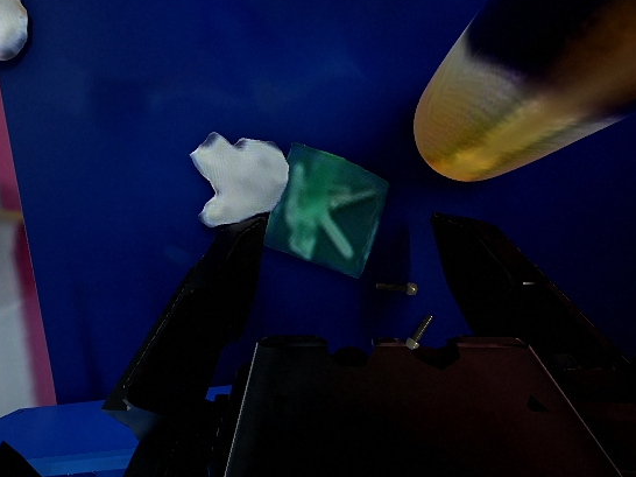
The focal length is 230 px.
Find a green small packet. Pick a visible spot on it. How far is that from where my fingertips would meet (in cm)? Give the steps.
Where the fingertips would meet: pixel (346, 221), depth ≈ 10.8 cm
Green small packet: pixel (318, 224), depth ≈ 12.0 cm
Ahead = object depth - fingertip depth = 12.0 - 10.8 = 1.2 cm
Right of the fingertips ≈ -1.2 cm
Down from the fingertips ≈ 0.0 cm
Straight-line distance = √(ahead² + right² + down²) = √(1.2² + (-1.2)² + 0.0²) = 1.7 cm
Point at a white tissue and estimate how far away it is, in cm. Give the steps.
Pixel: (248, 189)
Edge pixels: (208, 180), (288, 169)
Span in pixels = √((288 - 208)² + (180 - 169)²) = 81 px
Physical span ≈ 4.2 cm
Depth = focal length · physical span / span in pixels = 230 · 4.2 / 81 = 11.9 cm
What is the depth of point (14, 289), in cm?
16.5
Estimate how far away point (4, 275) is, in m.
0.161
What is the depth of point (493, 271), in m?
0.065
